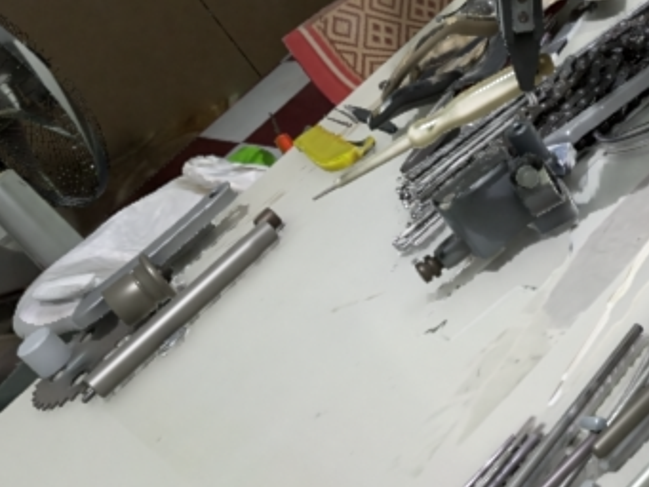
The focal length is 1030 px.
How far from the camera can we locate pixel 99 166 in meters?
1.674

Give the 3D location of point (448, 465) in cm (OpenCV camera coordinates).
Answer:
(6.1, 10.9, 50.4)

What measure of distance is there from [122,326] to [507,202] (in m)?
0.442

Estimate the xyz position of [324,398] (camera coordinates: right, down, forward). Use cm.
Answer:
(0.1, 9.3, 62.7)

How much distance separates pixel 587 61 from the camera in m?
0.687

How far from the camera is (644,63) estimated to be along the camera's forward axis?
0.667m

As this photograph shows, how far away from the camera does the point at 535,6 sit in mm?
487

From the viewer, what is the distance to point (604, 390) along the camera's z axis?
47.1cm

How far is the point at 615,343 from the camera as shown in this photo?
492 mm

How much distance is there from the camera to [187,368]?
785mm

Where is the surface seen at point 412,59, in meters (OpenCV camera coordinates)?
(0.069, -0.144, 0.807)

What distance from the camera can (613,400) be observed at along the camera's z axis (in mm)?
462

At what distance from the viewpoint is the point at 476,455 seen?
1.625ft
